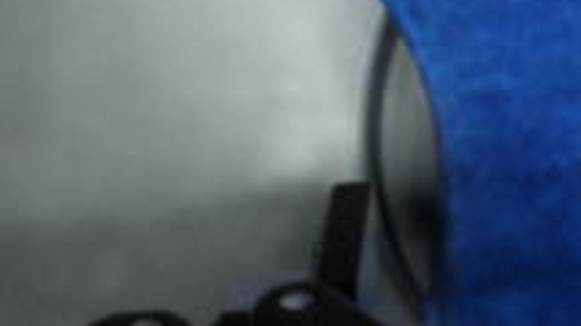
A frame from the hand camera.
The point at 112,245 to the point at 446,28, how far in inches? Round it.
=> 3 inches
What's the range from the camera to the point at 74,150 in inches? Round it.
=> 7 inches
What's the camera depth reading for the point at 506,115 in inches? Round it.
=> 6 inches
Is the point at 112,245 located more distant from the camera compared to the point at 446,28? Answer yes or no.
=> yes
Estimate the camera's range to the point at 416,172. Report lengths in inches. Round it.
=> 7 inches
Is the point at 93,278 more than 3 inches from where the picture was taken? Answer yes or no.
=> yes
distance camera the point at 1,112
Report lengths in inches. Round it.
=> 7 inches
Taking depth into account, what's the distance between the point at 416,172 and the point at 1,112 in inches? Round it.
=> 3 inches
